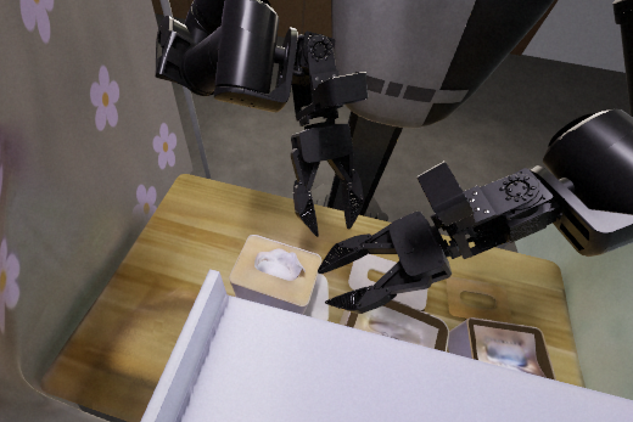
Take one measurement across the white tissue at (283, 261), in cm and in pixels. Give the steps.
Actual span ≈ 8.8 cm
Opposite edges: (256, 254), (304, 268)
Span in pixels = sqrt((304 - 256)^2 + (268 - 254)^2) = 50 px
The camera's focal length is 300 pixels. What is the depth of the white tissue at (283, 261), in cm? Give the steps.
Distance = focal length * actual span / span in pixels = 300 * 8.8 / 50 = 52.8 cm
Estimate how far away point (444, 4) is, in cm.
37.8
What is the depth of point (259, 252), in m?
0.530
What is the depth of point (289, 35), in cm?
40.7
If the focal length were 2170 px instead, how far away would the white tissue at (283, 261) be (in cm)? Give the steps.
Distance = focal length * actual span / span in pixels = 2170 * 8.8 / 50 = 381.9 cm
